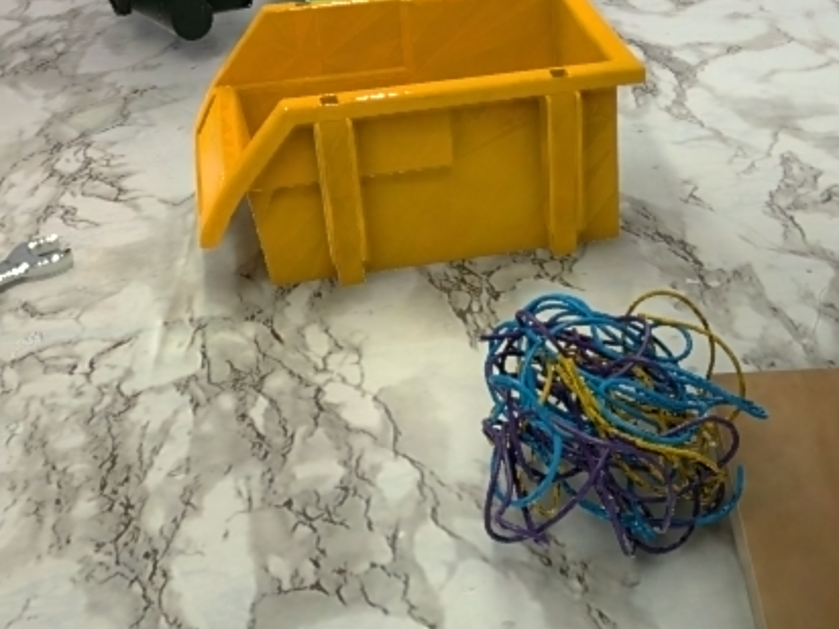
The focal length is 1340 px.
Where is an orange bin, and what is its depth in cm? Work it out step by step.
Location: (520, 76)
Edge pixels: (195, 155), (616, 115)
Size in the image = √((616 − 195)² + (155 − 115)²) = 423 px
Physical size ≈ 17.8 cm
Distance from the camera = focal length × physical size / size in the image = 1340 × 17.8 / 423 = 56.4 cm
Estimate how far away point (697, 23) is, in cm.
81.1
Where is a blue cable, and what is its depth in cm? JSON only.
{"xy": [725, 399], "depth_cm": 40.6}
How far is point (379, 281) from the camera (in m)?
0.545
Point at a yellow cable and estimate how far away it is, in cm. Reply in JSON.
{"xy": [599, 424], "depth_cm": 38.5}
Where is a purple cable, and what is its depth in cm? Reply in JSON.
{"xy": [581, 493], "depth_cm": 37.3}
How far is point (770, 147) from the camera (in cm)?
65.1
